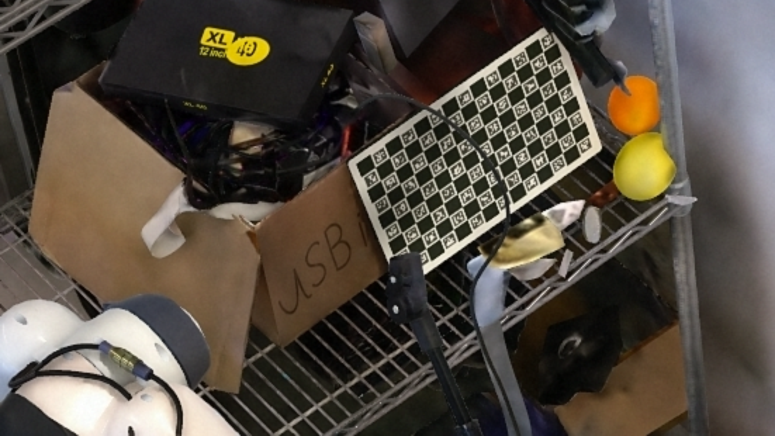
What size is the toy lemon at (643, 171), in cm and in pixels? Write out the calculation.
Physical size ~ 7.0 cm
Endpoints: (629, 140), (655, 196)
Size in the image = sqrt((655 - 629)**2 + (196 - 140)**2) = 62 px
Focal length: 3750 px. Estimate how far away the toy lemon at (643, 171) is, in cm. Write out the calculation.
Distance from the camera = focal length * physical size / size in the image = 3750 * 7.0 / 62 = 423.4 cm
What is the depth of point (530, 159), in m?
4.264
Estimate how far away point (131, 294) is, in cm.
425.1
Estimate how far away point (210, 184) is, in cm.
410.5
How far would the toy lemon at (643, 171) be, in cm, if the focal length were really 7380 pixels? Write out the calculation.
Distance from the camera = focal length * physical size / size in the image = 7380 * 7.0 / 62 = 833.2 cm
